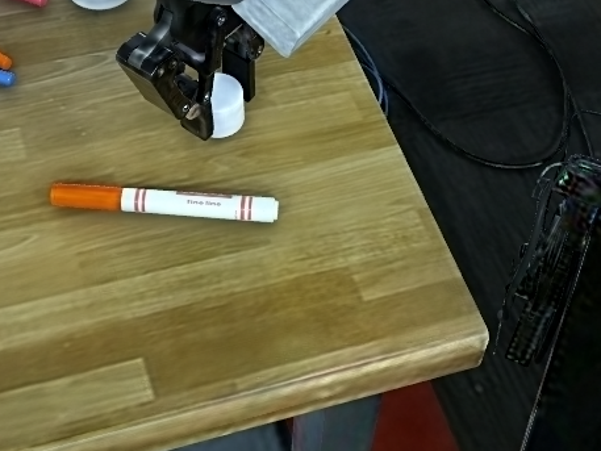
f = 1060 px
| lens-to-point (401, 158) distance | 2.3 ft |
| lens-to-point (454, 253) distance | 5.2 ft |
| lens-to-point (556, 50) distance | 6.1 ft |
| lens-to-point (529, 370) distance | 4.8 ft |
